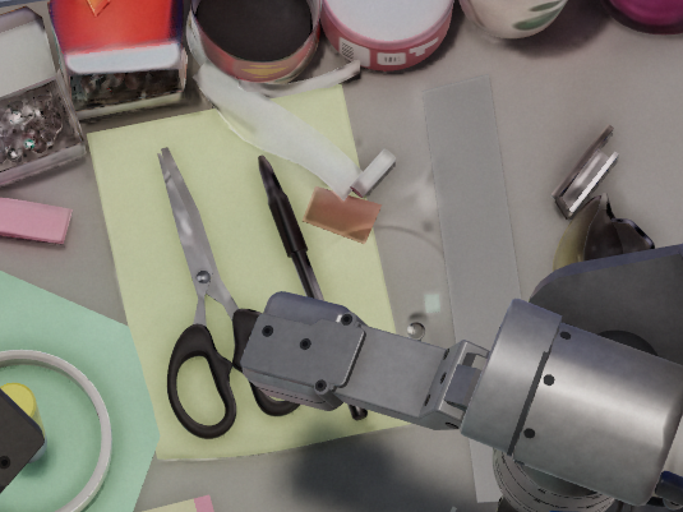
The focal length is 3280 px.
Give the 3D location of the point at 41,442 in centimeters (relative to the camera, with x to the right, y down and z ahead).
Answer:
(-11.5, 7.1, 125.7)

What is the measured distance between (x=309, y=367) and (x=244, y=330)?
0.194 meters

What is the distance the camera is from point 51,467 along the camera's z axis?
155.1 centimetres

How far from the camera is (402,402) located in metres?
1.354

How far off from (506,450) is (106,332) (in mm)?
358

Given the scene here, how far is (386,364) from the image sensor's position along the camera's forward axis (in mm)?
1363

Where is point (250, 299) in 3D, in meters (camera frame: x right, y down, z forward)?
(-0.044, 0.021, 1.575)

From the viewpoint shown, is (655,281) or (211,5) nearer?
(655,281)

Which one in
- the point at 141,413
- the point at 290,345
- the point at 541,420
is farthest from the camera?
the point at 141,413

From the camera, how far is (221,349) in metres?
1.568

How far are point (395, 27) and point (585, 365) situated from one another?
0.367 metres

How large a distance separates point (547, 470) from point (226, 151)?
0.389m

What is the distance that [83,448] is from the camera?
1554mm

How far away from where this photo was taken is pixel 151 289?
1.576 metres

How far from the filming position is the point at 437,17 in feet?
5.155

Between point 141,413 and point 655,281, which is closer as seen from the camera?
point 655,281

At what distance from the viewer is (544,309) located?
1.265 meters
